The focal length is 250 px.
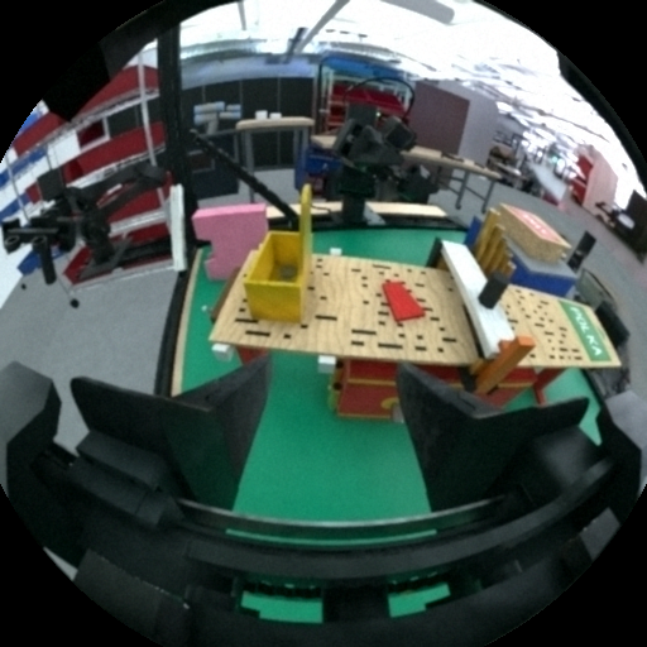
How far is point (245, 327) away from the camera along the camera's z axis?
16.7cm

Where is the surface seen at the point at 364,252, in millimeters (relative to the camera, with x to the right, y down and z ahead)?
(85, -148, 497)

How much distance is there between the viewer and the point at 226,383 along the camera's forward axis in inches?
2.77

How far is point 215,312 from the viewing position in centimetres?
18.0

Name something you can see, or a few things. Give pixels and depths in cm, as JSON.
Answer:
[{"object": "red trapezoidal block", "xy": [393, 295], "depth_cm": 19.1}, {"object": "yellow tip box", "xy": [264, 269], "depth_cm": 18.3}, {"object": "tango board", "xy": [518, 241], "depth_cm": 29.4}]

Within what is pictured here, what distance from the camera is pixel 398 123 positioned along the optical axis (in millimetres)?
281

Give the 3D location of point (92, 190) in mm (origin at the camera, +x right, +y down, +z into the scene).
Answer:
(-502, -290, 316)

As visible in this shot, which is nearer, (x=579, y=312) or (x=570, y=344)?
(x=570, y=344)

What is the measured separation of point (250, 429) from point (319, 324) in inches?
4.05

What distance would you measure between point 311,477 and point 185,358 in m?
0.228

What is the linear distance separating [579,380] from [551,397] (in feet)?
0.430

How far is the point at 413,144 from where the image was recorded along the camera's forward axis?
0.326 meters

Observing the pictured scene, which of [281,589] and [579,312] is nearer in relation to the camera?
[281,589]

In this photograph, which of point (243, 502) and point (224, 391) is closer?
point (224, 391)

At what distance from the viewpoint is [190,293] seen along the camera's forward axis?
40.0 centimetres

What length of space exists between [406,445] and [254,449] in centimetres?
17.0

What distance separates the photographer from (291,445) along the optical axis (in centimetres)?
24.7

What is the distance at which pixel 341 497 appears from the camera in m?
0.212
